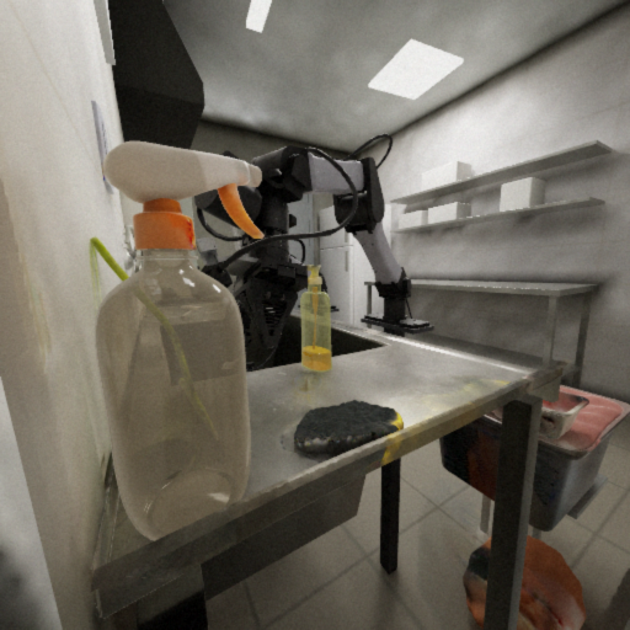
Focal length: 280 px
**Of the yellow pump bottle at 313,321 and the grey tub at 549,505, which is a longer way from the camera?
1. the grey tub 2. the yellow pump bottle**
1.

**distance from the grey tub at 549,505 to the large clear plastic spray bottle at 165,309?
1. 1307mm 2. 843mm 3. 351mm 4. 544mm**
2.

**The yellow pump bottle at 313,321 is how far from the green squeegee at 123,273?
1. 31mm 2. 131mm 3. 270mm 4. 63mm**
3.

**The point at 500,398 is how far from the point at 179,129?
1. 2166mm 2. 4383mm 3. 1071mm 4. 8869mm**
1.

**What's the 3D distance the point at 546,399 to the point at 129,117?
1. 2212mm 2. 5009mm 3. 3328mm 4. 1469mm**
1.

**Which is closer: the large clear plastic spray bottle at 165,309, the green squeegee at 123,273?
1. the green squeegee 2. the large clear plastic spray bottle**
2.

**Who's farther from the camera here, the point at 179,129 or the point at 384,487?
1. the point at 179,129 2. the point at 384,487**
1.

